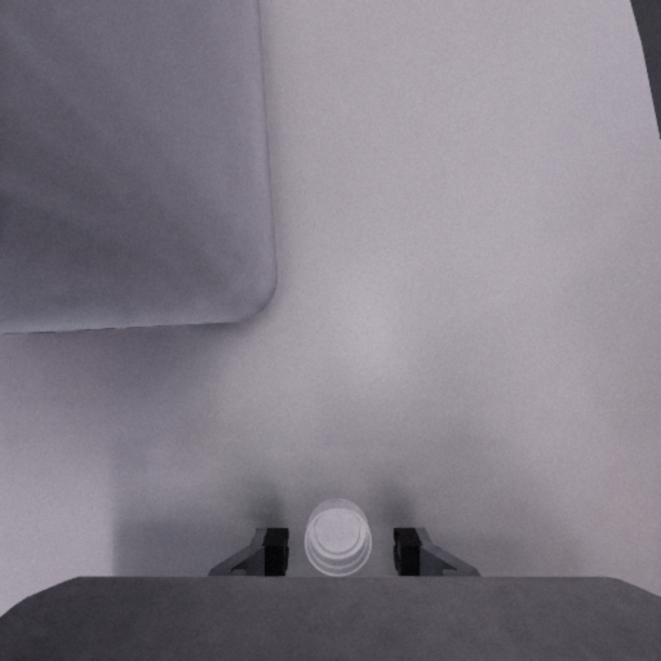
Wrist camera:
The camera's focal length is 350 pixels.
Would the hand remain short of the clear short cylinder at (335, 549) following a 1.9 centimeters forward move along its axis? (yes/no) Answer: no
